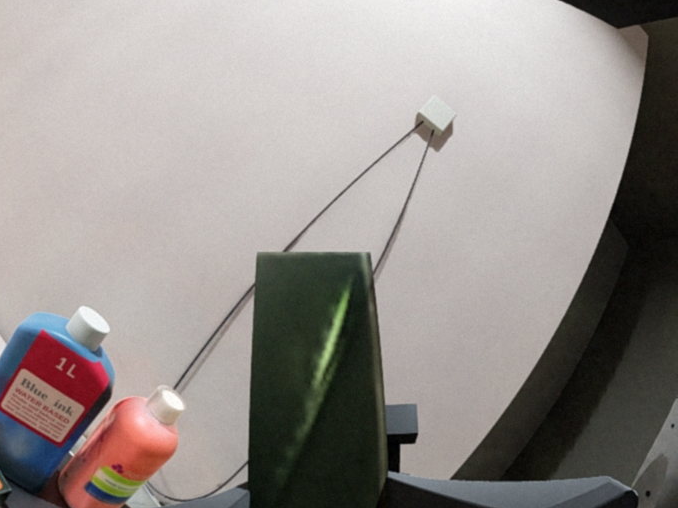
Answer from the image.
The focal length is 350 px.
The TCP must translate sideways to align with the large blue ink bottle at x=32, y=423, by 9.4 inches left.
The TCP must translate sideways to align with the large coral paint bottle at x=121, y=457, by 6.6 inches left.
Looking down the gripper's axis, the fingertips are behind the large blue ink bottle at x=32, y=423 by 5.8 inches.
Measured along the approach axis, the fingertips are short of the large coral paint bottle at x=121, y=457 by 7.3 inches.
